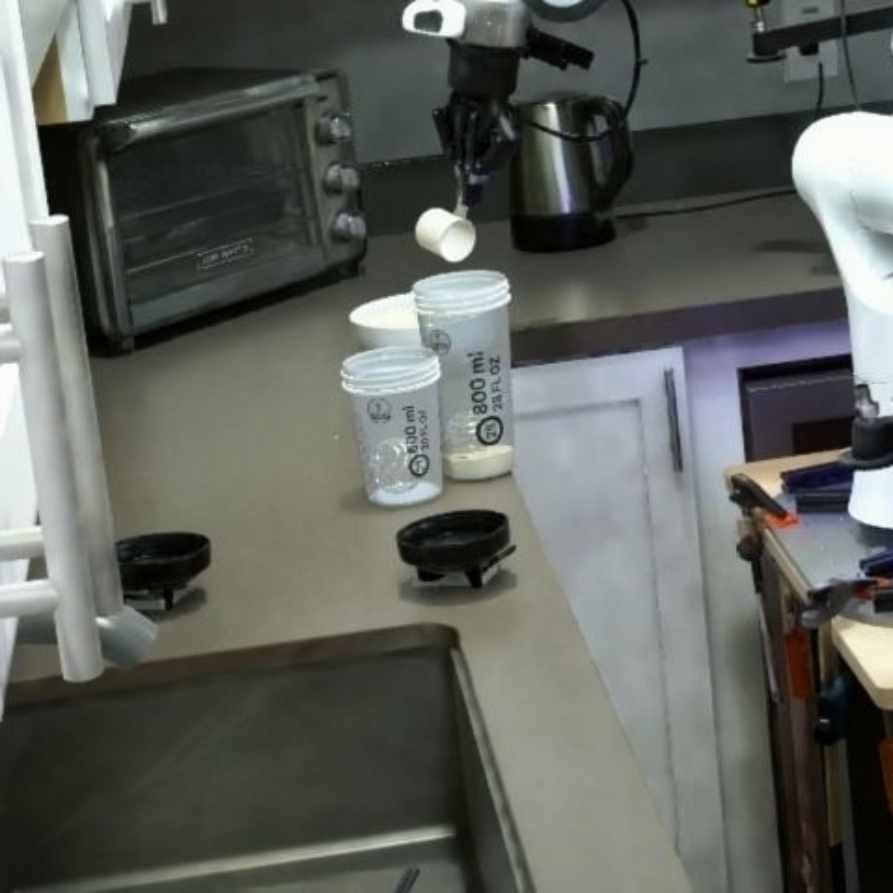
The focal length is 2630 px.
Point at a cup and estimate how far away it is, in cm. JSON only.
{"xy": [384, 388], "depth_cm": 241.7}
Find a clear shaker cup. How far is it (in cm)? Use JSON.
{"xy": [467, 364], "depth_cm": 247.6}
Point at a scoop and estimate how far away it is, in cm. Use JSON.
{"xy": [435, 226], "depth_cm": 280.1}
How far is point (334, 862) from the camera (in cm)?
215.8
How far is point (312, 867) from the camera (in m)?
2.152
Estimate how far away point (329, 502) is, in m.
2.487
